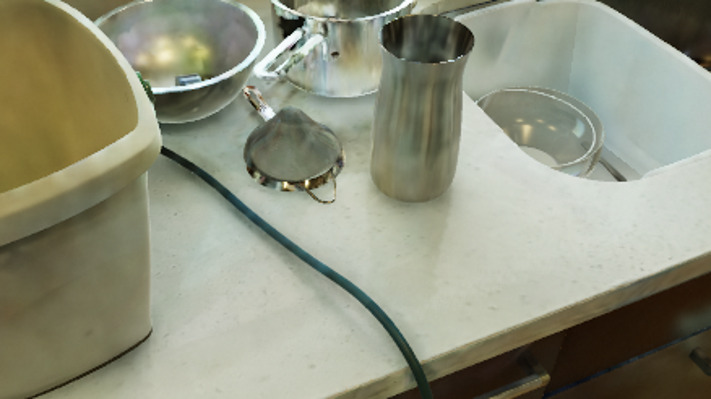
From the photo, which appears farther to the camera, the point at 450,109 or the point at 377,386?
the point at 450,109

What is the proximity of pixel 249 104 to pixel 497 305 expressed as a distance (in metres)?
0.369

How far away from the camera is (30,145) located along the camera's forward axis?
1.905ft

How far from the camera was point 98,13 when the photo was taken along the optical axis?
3.051 ft

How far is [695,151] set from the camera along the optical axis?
3.217 feet

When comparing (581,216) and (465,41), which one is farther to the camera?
(581,216)

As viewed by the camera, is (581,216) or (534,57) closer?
(581,216)

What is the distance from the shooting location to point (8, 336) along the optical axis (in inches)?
18.69

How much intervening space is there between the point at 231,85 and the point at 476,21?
16.62 inches

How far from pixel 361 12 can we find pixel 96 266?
0.549 m

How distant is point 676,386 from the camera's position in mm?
931

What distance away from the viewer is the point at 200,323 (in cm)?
59.6

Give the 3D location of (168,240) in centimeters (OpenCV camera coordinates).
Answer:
(-17.3, 3.8, 66.2)

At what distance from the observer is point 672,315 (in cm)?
78.2

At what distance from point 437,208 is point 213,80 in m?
0.253

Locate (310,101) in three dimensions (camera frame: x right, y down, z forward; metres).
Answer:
(-0.051, -0.111, 0.824)

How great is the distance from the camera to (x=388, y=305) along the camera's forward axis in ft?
2.016
